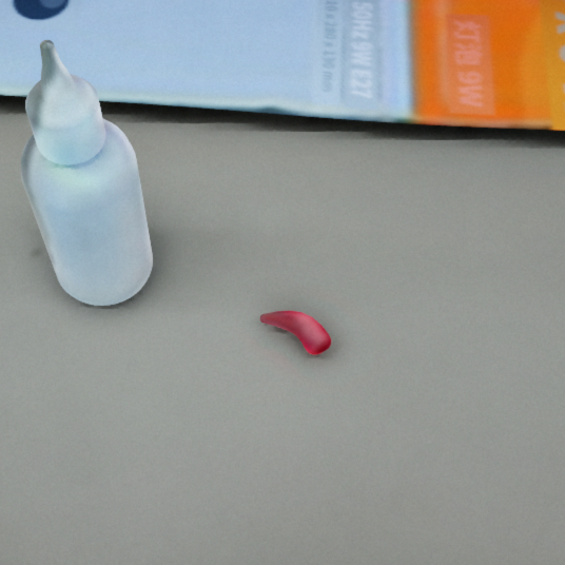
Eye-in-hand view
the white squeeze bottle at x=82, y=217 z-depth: 230 millimetres
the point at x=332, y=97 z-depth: 309 millimetres
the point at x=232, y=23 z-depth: 326 millimetres
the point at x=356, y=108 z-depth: 307 millimetres
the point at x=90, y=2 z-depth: 329 millimetres
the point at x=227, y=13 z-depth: 329 millimetres
